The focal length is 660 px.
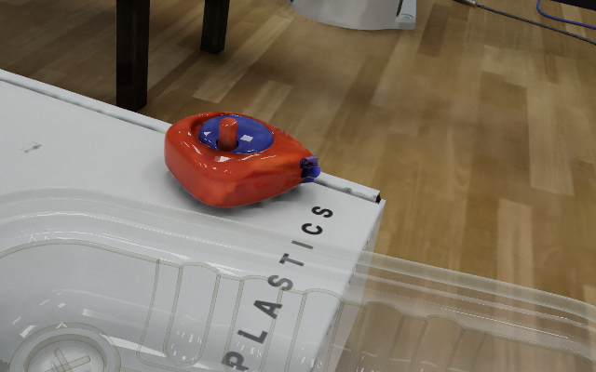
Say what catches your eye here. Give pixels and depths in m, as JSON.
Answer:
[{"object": "dark brown stand", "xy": [132, 9], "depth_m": 0.530}]

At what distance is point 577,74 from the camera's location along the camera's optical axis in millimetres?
824

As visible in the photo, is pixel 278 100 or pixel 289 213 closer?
pixel 289 213

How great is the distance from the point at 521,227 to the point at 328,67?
0.298m

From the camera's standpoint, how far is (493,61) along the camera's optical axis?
0.817 meters

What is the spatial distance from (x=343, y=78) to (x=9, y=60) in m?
0.335

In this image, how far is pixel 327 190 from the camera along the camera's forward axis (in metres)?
0.329

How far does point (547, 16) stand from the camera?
98.6 cm

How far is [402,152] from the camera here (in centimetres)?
59.8

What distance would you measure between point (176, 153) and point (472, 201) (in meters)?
0.322

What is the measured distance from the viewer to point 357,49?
0.782 meters

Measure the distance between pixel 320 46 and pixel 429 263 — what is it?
379 millimetres

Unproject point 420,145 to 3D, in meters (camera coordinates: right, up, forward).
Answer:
(0.115, 0.038, 0.613)

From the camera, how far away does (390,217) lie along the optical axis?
511 mm

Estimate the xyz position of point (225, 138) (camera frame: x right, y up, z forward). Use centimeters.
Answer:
(-3.2, 2.1, 28.9)

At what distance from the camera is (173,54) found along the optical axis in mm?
695

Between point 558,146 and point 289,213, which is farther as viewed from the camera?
point 558,146

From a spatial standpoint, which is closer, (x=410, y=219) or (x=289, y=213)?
(x=289, y=213)
